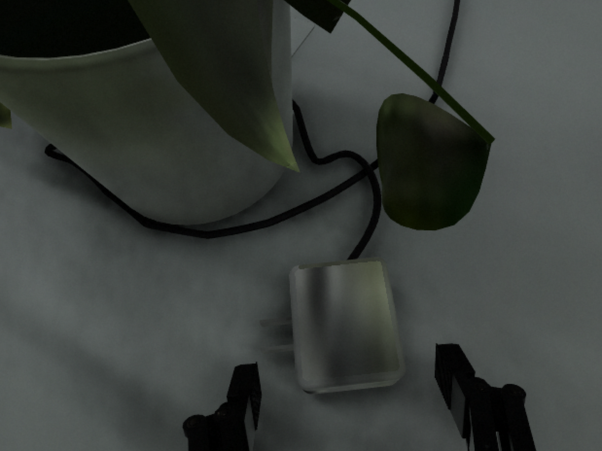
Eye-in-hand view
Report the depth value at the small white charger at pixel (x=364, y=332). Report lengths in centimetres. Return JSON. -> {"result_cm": 17.1}
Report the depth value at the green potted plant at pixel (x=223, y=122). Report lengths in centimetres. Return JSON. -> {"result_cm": 3.9}
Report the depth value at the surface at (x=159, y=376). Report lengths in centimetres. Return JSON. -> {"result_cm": 20.2}
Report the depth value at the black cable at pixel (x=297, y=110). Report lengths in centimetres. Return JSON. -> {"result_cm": 25.5}
